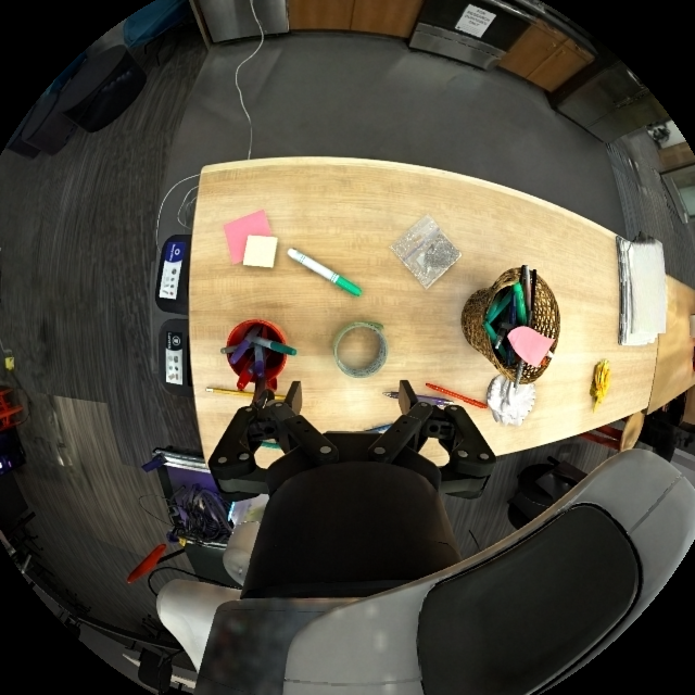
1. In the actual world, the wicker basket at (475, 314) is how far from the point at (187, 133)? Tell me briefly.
It comes to 1.975 meters.
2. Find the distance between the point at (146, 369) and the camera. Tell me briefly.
1.341 meters from the camera.
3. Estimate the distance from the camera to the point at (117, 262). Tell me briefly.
About 1.236 meters.
